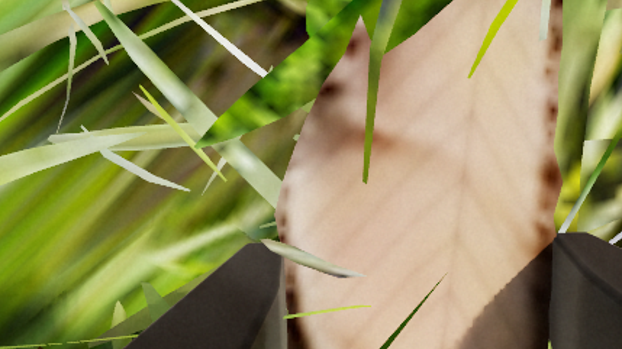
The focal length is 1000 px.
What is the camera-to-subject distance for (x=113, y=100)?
15.6cm

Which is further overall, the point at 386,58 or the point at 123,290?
the point at 123,290

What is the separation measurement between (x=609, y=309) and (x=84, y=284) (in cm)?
8.7

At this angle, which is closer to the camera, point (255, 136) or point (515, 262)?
point (515, 262)

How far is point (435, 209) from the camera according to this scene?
0.111 meters

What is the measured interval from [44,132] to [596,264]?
83 millimetres

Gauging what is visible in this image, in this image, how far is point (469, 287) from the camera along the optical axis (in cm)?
11.1

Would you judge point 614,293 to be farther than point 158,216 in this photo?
No

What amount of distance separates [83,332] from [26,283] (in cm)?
1.4

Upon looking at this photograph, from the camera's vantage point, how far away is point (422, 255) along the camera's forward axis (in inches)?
4.41

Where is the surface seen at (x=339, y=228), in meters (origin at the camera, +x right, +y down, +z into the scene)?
(0.003, 0.006, 0.111)

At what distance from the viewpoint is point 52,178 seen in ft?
0.481

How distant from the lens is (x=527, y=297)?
0.360 feet

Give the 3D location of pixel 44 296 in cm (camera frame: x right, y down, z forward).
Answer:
(-3.8, 1.7, 14.4)

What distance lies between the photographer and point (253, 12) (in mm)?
171

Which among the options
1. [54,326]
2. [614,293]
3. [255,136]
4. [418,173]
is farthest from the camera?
[255,136]

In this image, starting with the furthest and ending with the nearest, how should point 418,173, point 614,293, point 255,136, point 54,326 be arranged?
point 255,136, point 54,326, point 418,173, point 614,293

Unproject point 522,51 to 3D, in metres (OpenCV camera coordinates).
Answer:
(0.022, -0.013, 0.106)

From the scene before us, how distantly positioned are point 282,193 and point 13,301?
0.174 ft

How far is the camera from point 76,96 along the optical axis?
0.148 metres

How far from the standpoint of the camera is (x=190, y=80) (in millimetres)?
168

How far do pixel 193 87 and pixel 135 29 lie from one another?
0.016 meters
